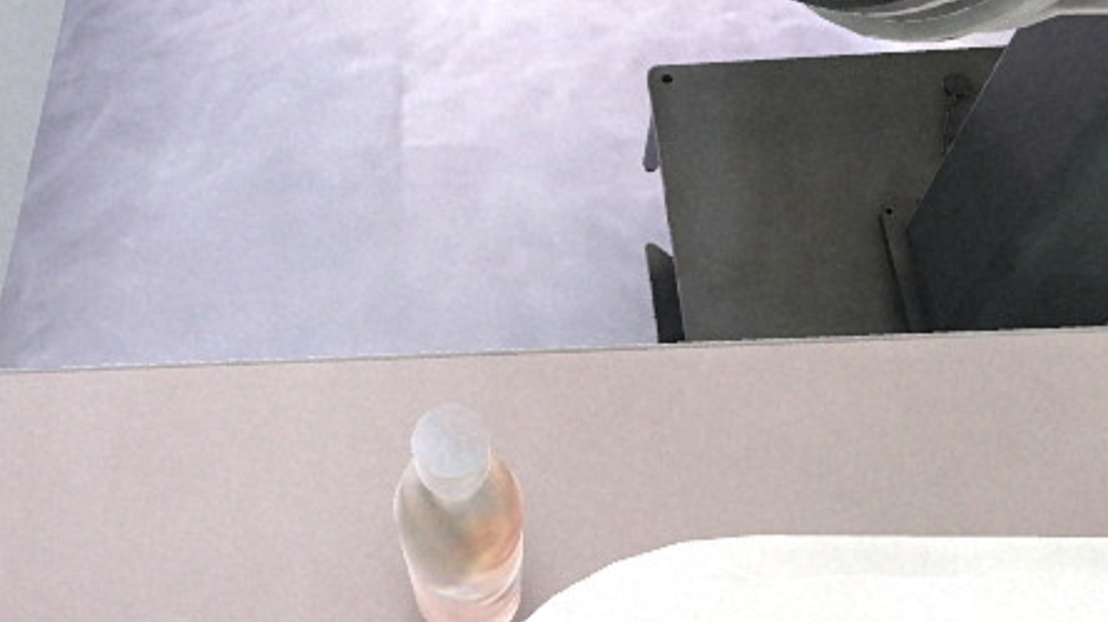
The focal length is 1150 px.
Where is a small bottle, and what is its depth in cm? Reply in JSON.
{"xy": [461, 478], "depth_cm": 32.6}
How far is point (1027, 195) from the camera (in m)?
0.843
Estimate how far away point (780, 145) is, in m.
1.160
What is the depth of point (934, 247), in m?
1.017
